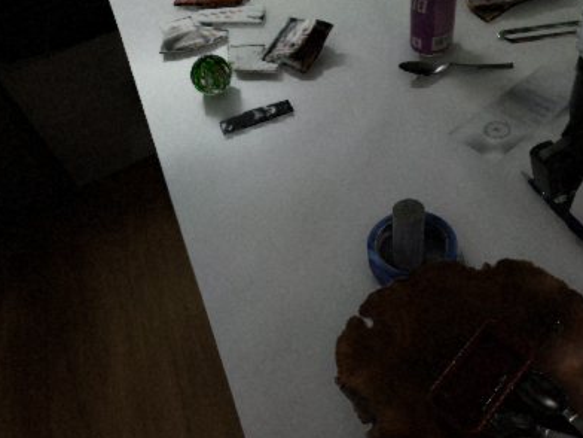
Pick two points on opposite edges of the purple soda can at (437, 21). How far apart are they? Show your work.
Actual span ≈ 6.4 cm
Endpoints: (410, 21), (454, 22)
Span in pixels = sqrt((454 - 410)^2 + (22 - 21)^2) = 44 px
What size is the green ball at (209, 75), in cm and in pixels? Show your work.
Actual span ≈ 6.3 cm
Endpoints: (196, 89), (225, 59)
Span in pixels = sqrt((225 - 196)^2 + (89 - 59)^2) = 42 px
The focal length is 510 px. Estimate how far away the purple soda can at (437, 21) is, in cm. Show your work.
Distance = focal length * actual span / span in pixels = 510 * 6.4 / 44 = 74.2 cm
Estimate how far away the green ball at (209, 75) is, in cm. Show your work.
Distance = focal length * actual span / span in pixels = 510 * 6.3 / 42 = 76.5 cm
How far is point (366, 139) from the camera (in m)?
0.693
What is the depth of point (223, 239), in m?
0.628
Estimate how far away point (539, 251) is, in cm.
55.1
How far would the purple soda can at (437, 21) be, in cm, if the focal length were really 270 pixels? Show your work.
Distance = focal length * actual span / span in pixels = 270 * 6.4 / 44 = 39.3 cm
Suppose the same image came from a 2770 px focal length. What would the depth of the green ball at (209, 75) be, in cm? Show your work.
Distance = focal length * actual span / span in pixels = 2770 * 6.3 / 42 = 415.5 cm
